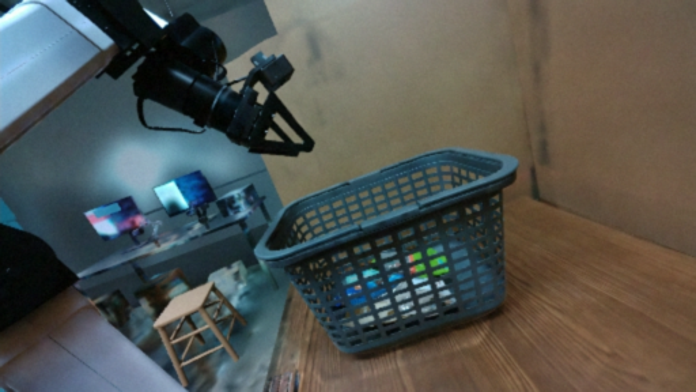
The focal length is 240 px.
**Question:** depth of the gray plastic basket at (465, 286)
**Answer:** approx. 50.3 cm

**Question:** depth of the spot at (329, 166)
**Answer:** approx. 73.0 cm

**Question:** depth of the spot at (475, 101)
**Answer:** approx. 68.3 cm

